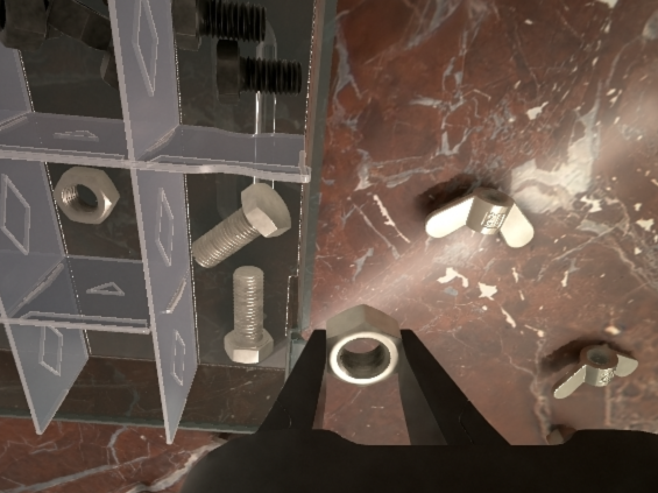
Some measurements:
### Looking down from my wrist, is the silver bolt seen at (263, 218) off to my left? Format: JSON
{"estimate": true}

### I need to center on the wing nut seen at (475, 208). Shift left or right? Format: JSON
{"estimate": "right"}

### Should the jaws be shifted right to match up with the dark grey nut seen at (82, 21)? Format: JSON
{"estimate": false}

